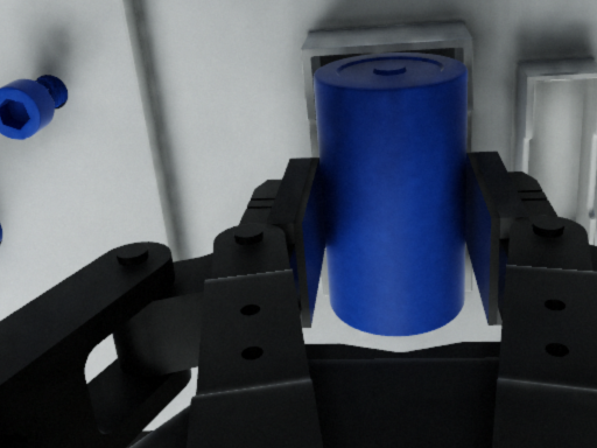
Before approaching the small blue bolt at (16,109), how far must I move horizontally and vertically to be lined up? About 0.090 m to the left and 0.017 m up.
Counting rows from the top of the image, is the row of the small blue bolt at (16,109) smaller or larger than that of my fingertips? The row number is smaller for the small blue bolt at (16,109).
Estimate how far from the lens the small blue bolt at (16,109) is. 0.163 m from the camera.
